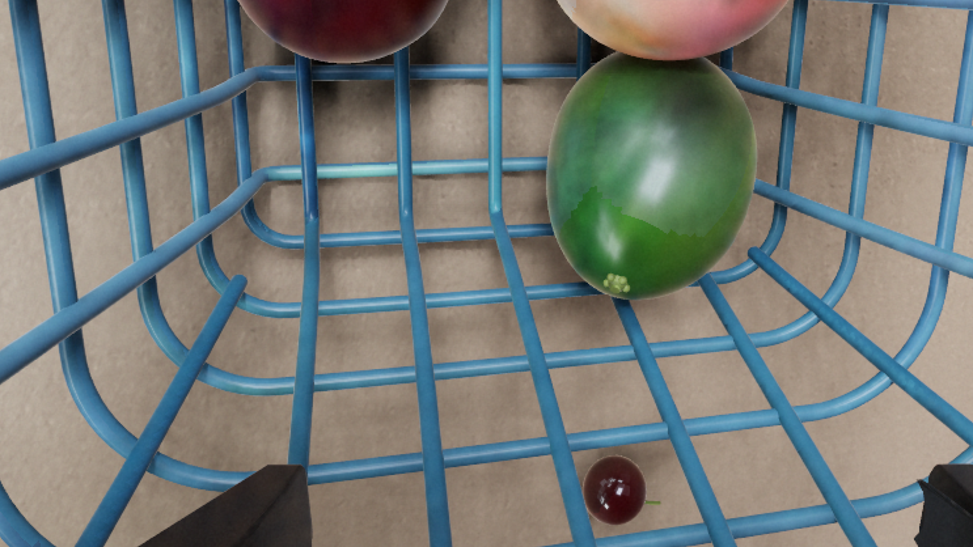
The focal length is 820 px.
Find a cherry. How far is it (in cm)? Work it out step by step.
Pixel: (604, 487)
Edges: (597, 462), (632, 519)
Size in pixels = sqrt((632 - 597)**2 + (519 - 462)**2) = 67 px
Physical size ~ 2.2 cm
Depth = focal length * physical size / size in pixels = 820 * 2.2 / 67 = 26.9 cm
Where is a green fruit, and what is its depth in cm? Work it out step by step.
Pixel: (631, 211)
Edges: (546, 170), (754, 183)
Size in pixels = sqrt((754 - 546)**2 + (183 - 170)**2) = 208 px
Physical size ~ 5.5 cm
Depth = focal length * physical size / size in pixels = 820 * 5.5 / 208 = 21.7 cm
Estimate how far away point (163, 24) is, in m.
0.232
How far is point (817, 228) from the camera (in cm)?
29.9
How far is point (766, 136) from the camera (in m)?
0.286
